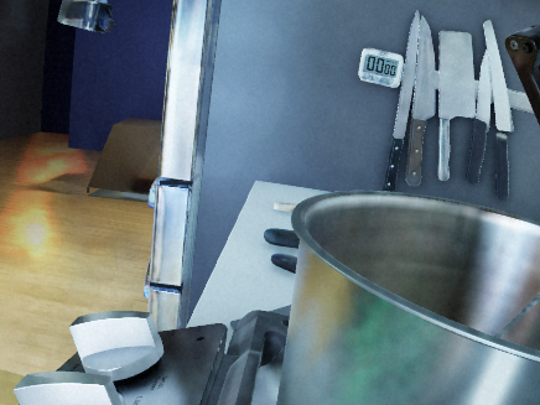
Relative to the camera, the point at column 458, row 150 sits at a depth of 37.3 inches.
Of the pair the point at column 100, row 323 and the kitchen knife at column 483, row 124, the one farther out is the kitchen knife at column 483, row 124.
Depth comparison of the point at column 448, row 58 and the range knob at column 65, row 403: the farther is the point at column 448, row 58.
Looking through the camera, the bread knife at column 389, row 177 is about 37.3 inches away.
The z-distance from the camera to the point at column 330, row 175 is 38.7 inches.
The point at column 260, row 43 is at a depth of 36.8 inches.
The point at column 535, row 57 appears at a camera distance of 9.0 inches.
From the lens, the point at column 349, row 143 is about 38.0 inches away.
